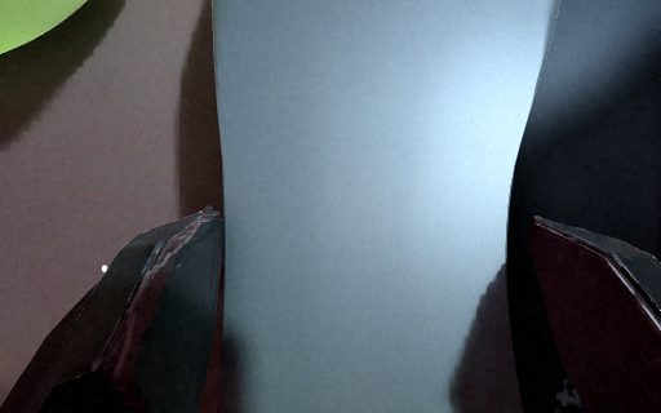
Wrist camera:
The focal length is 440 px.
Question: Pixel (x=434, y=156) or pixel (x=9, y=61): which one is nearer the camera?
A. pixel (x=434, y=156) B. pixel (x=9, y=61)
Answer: A

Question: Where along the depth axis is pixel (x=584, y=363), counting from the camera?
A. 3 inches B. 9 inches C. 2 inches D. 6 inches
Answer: A

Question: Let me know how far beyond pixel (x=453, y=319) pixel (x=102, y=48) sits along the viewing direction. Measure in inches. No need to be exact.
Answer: 3 inches

